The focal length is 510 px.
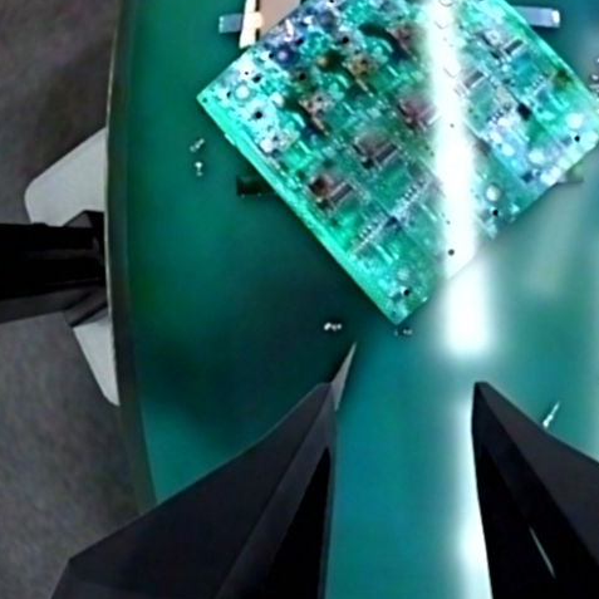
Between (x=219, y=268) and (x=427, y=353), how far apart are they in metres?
0.11

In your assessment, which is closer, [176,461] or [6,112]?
[176,461]

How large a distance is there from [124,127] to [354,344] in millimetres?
166

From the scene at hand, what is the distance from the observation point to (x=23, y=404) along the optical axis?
118.5 centimetres

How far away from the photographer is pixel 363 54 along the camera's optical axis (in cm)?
22.0

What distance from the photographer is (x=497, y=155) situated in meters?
0.21

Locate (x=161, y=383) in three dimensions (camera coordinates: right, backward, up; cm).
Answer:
(-7.4, -26.3, -4.4)

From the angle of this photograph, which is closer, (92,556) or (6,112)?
(92,556)

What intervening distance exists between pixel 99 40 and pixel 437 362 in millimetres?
1174

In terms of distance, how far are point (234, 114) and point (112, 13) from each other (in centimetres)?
108.4

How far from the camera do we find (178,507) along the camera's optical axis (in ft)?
0.20

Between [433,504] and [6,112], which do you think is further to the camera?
[6,112]

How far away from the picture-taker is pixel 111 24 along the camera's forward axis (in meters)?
1.04

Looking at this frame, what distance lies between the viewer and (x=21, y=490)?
1.22 metres

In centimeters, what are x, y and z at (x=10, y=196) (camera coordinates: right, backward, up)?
(-73.7, -113.3, 24.4)

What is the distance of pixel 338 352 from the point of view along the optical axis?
0.796 feet

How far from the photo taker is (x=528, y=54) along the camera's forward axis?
20.4 cm
